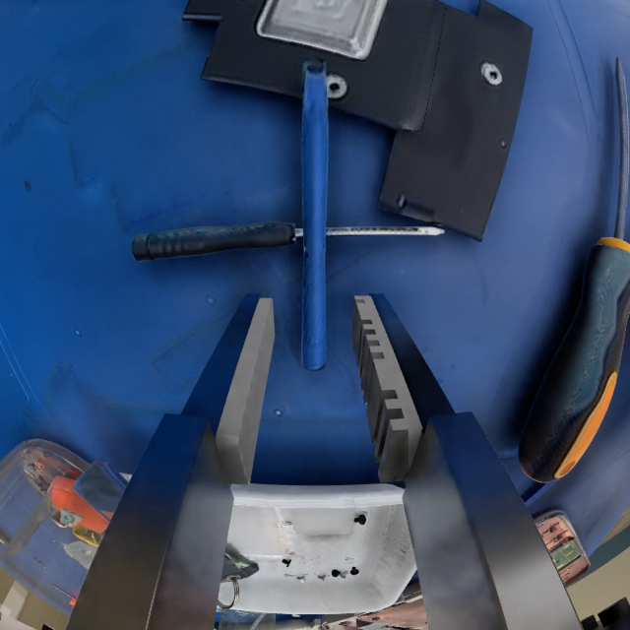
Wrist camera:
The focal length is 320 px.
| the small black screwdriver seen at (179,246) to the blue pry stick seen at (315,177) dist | 3.7 centimetres. |
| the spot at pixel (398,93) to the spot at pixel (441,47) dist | 2.1 centimetres. |
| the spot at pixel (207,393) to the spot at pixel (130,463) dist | 10.4 centimetres. |
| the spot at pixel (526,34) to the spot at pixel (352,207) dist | 7.9 centimetres. |
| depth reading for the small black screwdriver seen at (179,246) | 7.3 centimetres. |
